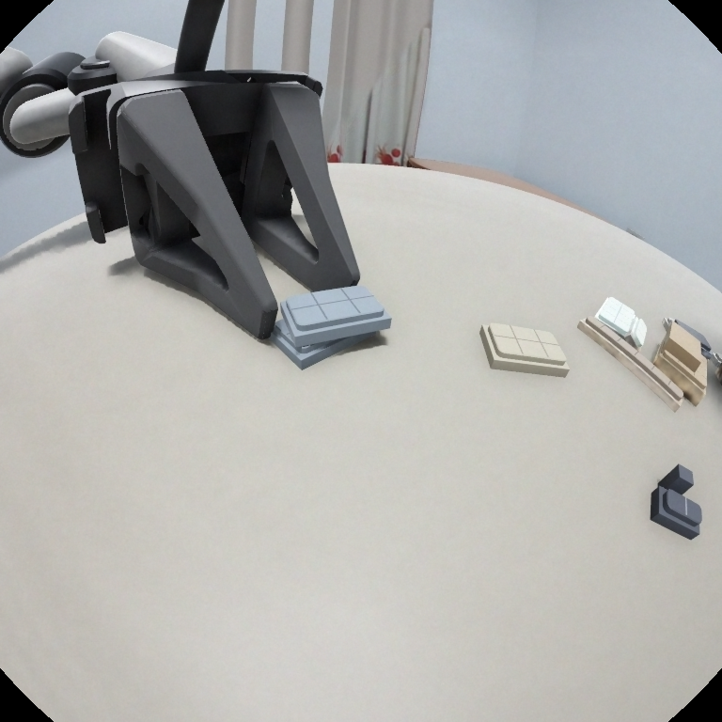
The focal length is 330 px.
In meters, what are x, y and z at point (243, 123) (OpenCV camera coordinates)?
(-0.042, -0.084, 0.090)

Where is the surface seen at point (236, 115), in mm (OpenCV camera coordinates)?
(-43, -85, 85)

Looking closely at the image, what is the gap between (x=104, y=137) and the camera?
0.234 ft

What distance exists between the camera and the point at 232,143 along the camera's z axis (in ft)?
0.37

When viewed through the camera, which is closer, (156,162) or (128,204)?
(156,162)

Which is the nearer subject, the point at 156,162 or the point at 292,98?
the point at 156,162

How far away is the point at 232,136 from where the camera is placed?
0.11 meters

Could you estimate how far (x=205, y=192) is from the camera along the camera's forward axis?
0.211ft

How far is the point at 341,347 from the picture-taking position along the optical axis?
0.08 metres

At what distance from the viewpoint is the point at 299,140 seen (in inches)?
3.17

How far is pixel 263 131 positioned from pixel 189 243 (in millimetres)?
47

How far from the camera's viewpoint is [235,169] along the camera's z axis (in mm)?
127

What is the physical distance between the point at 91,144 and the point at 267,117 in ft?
0.22

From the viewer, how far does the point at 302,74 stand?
0.10 meters

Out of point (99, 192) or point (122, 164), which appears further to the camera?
point (99, 192)
